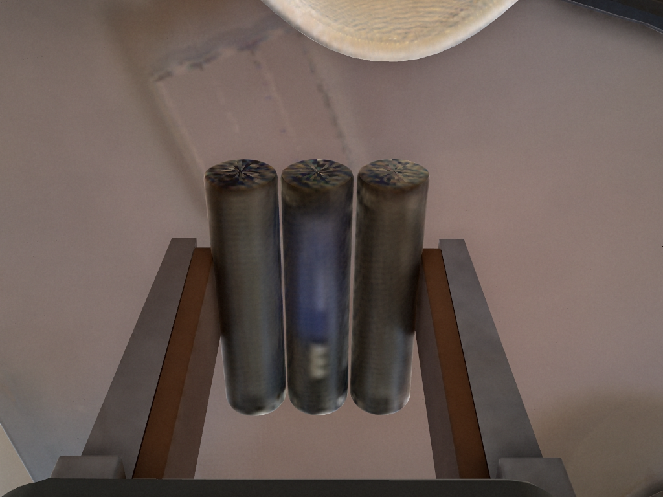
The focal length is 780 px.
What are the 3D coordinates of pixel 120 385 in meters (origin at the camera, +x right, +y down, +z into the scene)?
(-0.025, 0.016, 0.091)

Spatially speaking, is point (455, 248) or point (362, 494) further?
point (455, 248)

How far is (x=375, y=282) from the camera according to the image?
0.376 feet

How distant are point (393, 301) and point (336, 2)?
4.6 cm

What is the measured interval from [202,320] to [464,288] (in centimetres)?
3.6

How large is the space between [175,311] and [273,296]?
1.9 centimetres

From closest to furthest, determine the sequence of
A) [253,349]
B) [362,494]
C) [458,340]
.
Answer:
1. [362,494]
2. [458,340]
3. [253,349]

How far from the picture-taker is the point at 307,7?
0.111 meters

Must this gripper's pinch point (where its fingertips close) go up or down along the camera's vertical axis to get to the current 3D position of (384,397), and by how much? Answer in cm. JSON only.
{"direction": "down", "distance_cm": 1.8}

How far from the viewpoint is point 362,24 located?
0.378 feet

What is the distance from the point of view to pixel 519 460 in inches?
2.97

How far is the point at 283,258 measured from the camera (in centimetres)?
11.6

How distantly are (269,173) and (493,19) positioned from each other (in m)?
0.038

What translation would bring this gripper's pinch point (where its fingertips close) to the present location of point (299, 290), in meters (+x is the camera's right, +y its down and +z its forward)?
(-0.003, 0.000, -0.006)

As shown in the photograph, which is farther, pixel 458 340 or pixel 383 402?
pixel 383 402

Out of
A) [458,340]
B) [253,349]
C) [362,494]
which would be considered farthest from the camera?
[253,349]

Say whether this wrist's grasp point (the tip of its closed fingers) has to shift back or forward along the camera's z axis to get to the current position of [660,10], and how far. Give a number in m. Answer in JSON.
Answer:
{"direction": "forward", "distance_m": 0.024}

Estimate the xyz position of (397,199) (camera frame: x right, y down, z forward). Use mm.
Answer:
(9, -7, 106)

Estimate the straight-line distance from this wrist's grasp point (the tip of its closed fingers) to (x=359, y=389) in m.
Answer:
0.020

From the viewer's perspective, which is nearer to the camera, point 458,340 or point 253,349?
point 458,340

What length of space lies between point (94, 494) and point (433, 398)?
0.076 metres

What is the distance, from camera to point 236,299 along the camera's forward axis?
0.380 feet

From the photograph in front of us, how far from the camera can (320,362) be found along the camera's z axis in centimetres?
12.3

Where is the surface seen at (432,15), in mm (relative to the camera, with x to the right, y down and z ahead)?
(15, -35, 116)

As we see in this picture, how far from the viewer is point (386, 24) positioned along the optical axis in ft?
0.380

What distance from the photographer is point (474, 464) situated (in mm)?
82

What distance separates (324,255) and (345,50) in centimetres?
3.0
